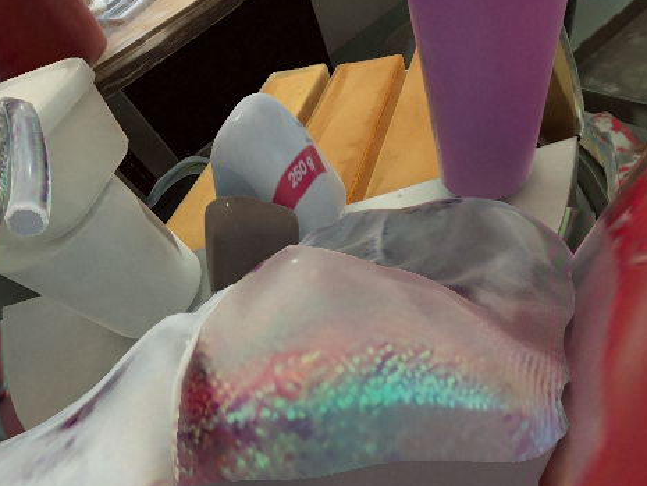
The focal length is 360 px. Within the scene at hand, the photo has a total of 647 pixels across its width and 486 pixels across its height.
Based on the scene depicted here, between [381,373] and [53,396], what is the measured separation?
1.122 feet

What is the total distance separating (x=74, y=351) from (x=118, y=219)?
6.41 inches

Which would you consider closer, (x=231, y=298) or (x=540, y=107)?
(x=231, y=298)

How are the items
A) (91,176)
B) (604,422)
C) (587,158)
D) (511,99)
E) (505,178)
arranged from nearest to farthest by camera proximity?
(604,422), (511,99), (91,176), (505,178), (587,158)

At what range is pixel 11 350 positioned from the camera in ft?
1.15

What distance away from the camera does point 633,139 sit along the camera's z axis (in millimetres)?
308

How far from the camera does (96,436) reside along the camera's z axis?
0.285ft

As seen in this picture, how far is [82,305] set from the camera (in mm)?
251

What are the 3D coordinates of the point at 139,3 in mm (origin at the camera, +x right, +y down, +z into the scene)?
(-455, -593, 913)

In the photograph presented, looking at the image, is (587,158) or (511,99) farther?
(587,158)

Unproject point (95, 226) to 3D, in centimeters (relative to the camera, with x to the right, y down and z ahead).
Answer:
(-14.2, -1.0, 22.6)

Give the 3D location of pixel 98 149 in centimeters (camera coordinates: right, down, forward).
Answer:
(-14.3, -5.9, 23.2)

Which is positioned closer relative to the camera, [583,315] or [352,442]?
[352,442]

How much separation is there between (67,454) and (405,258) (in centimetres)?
10.9

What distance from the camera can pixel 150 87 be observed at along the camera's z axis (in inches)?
47.46

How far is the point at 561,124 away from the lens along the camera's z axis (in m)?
0.38

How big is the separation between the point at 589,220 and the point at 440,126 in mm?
117

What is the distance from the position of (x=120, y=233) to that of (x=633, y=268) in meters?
0.26

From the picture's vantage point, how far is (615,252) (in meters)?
0.12

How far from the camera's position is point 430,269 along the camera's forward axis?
0.375 feet

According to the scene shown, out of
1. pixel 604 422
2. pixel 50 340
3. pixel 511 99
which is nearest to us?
pixel 604 422

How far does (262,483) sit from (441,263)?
0.08 metres

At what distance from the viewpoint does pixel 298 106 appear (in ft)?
1.72
